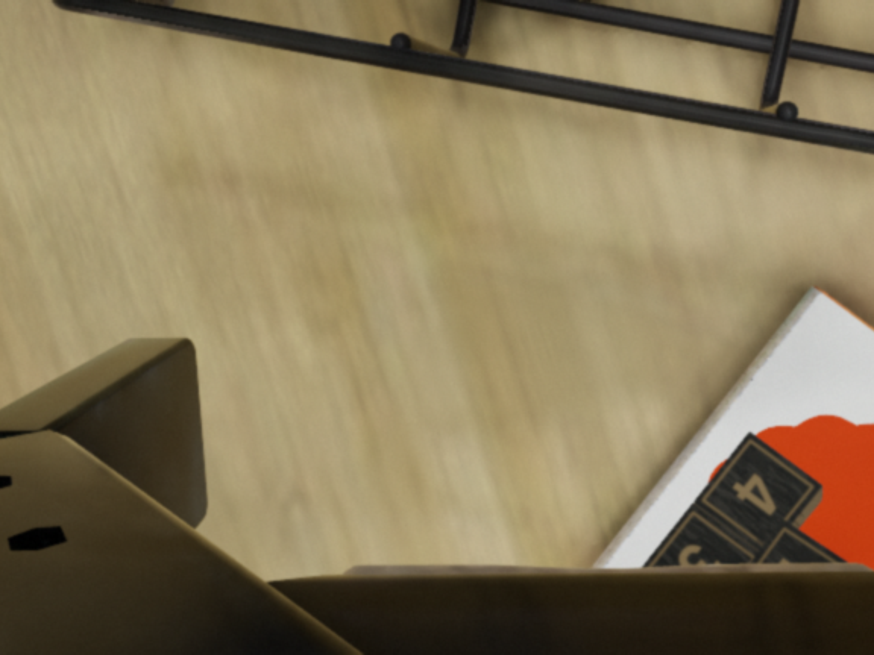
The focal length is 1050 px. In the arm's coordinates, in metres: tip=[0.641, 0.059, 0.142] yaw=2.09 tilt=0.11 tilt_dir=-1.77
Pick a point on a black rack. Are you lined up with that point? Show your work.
Black rack: pixel (286, 38)
Spot straight below the gripper: (612, 301)
Error right in the image ≈ -0.055 m
Error up in the image ≈ 0.050 m
Image right, in the arm's axes = (cos(yaw), sin(yaw)) = (cos(2.09), sin(2.09)) = (-0.496, 0.868)
Image up, in the arm's axes = (-sin(yaw), cos(yaw)) = (-0.868, -0.496)
Move = error right × image right + error up × image up = -0.055 × (-0.496, 0.868) + 0.050 × (-0.868, -0.496) = (-0.016, -0.073) m
New position = tip + move = (0.641, 0.059) + (-0.016, -0.073) = (0.625, -0.014) m
Length of the move = √((-0.016)² + (-0.073)²) = 0.075 m
Lined up (within 0.02 m)? 0.075 ≥ 0.02, so no
